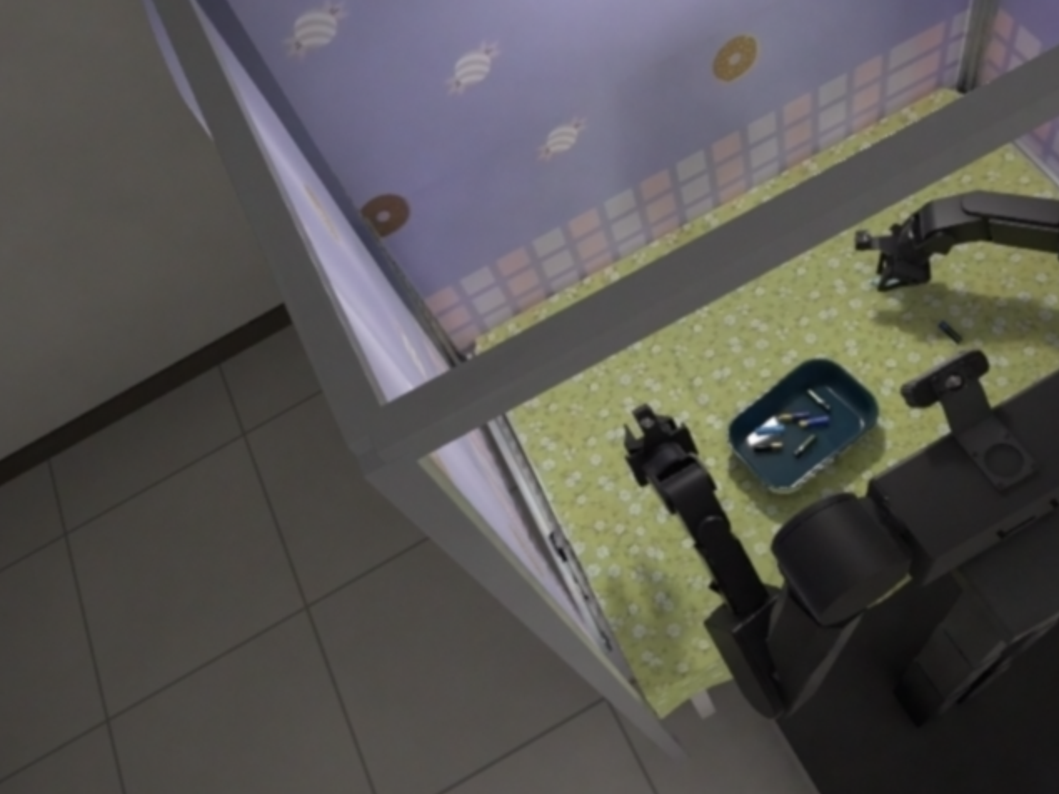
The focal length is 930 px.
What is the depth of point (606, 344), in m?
0.54
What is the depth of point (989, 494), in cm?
100.7
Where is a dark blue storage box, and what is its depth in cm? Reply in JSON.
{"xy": [839, 391], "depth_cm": 162.4}
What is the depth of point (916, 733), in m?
1.82
